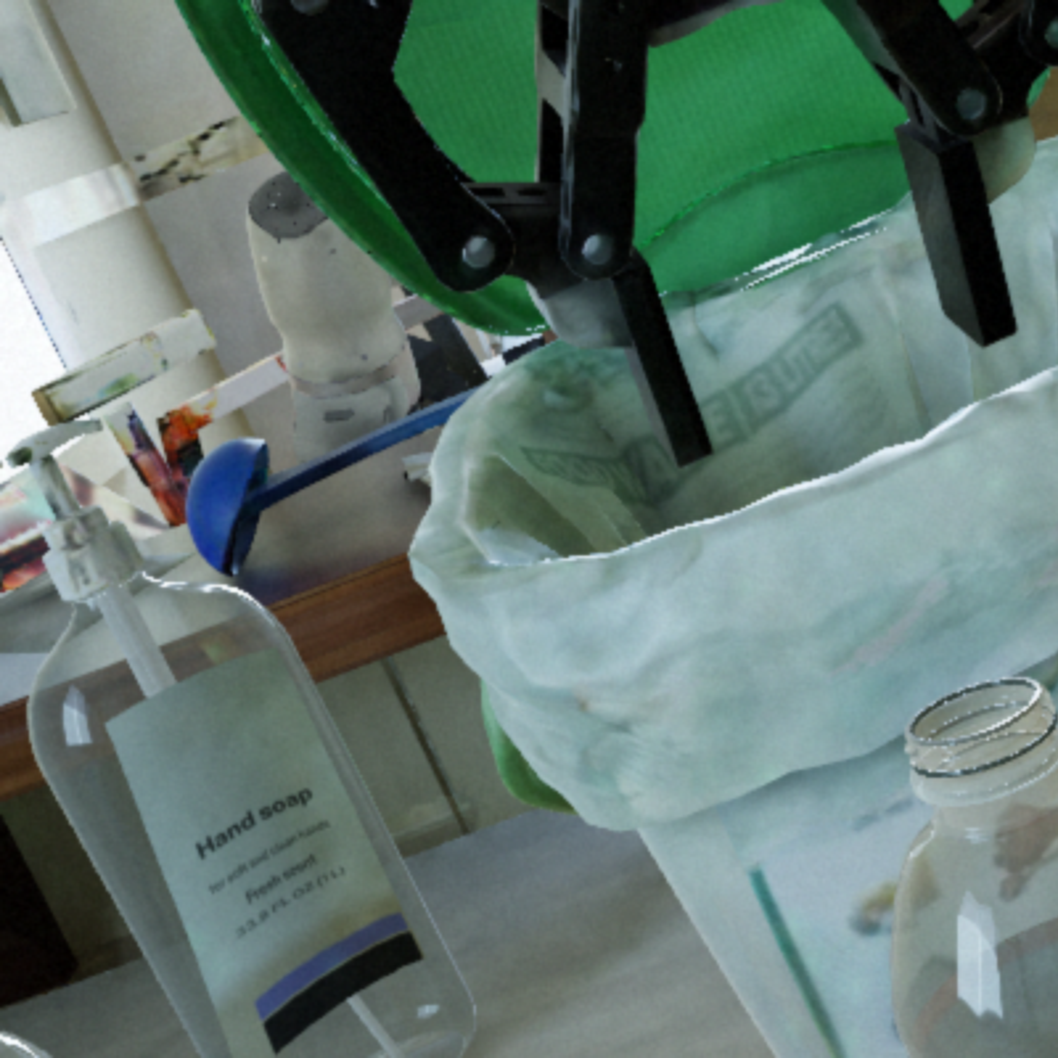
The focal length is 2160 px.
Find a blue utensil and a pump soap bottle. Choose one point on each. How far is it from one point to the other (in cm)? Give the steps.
Blue utensil: pixel (231, 474), depth ≈ 88.8 cm
Pump soap bottle: pixel (125, 699), depth ≈ 70.1 cm
Difference across the image ≈ 8.0 cm
Depth difference = 88.8 - 70.1 = 18.7 cm
Total distance = sqrt(difference across the image^2 + depth difference^2) = sqrt(8.0^2 + 18.7^2) = 20.3 cm
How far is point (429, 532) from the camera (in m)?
0.55
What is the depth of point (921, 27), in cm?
35.1
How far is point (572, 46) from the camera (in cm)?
33.3
